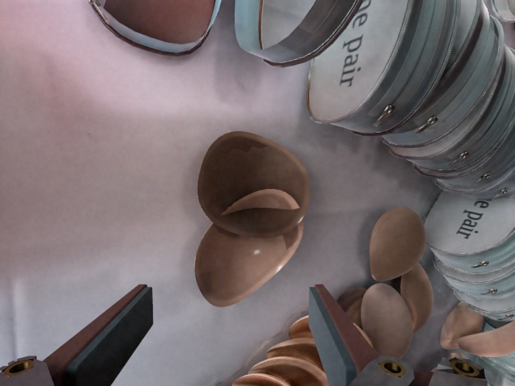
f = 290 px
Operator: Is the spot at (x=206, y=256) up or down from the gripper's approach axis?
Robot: Go down.
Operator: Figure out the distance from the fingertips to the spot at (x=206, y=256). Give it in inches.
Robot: Distance is 4.7in.
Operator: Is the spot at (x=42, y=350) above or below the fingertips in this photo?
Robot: The spot at (x=42, y=350) appears below the fingertips in the photo.
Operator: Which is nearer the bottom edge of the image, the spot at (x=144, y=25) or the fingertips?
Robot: The fingertips are closer to the bottom edge than the spot at (x=144, y=25).
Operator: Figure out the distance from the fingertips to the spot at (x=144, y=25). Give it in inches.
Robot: Distance is 8.7in.
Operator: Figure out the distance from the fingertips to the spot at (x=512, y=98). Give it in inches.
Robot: Distance is 14.0in.
